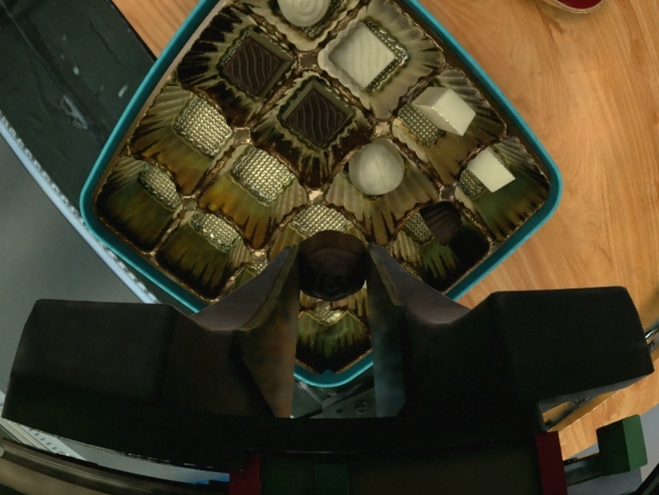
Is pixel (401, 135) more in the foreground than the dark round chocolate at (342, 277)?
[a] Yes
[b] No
[b]

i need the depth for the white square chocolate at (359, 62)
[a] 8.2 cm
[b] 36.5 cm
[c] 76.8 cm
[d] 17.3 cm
[d]

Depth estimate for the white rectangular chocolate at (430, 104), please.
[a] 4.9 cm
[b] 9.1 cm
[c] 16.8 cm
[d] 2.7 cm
[c]

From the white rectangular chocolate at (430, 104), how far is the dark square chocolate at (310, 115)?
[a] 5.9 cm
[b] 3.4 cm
[a]

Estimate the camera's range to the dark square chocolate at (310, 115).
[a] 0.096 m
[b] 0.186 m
[b]

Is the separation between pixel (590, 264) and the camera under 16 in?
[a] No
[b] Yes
[b]

